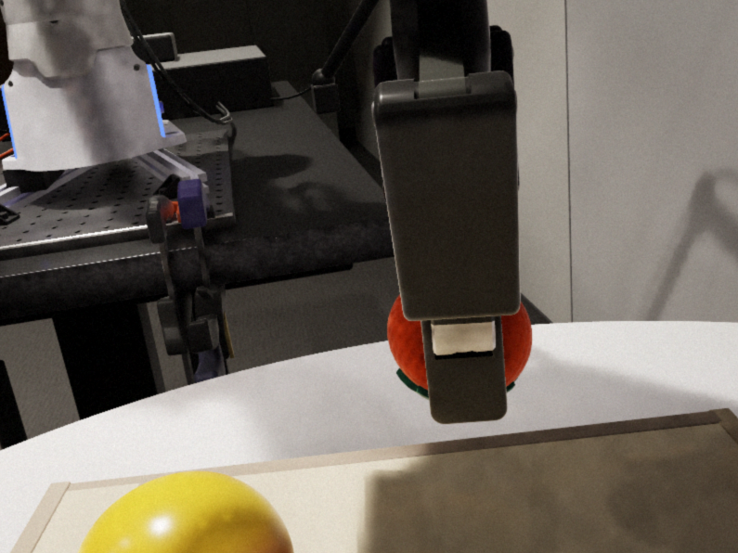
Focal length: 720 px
[request] Out of the point at column 165, row 511 and the point at column 662, row 34, which one is the farther away?
[reply] The point at column 662, row 34.
[request] The point at column 442, row 3 and the point at column 631, row 170: which one is nearer to the camera?
[reply] The point at column 442, row 3.
[request] closer one? the point at column 446, row 229 / the point at column 557, row 122
[reply] The point at column 446, row 229.
[request] Please determine how far apart the point at column 557, row 122 and the point at column 508, row 91 are. Use meters.
[reply] 1.804 m.
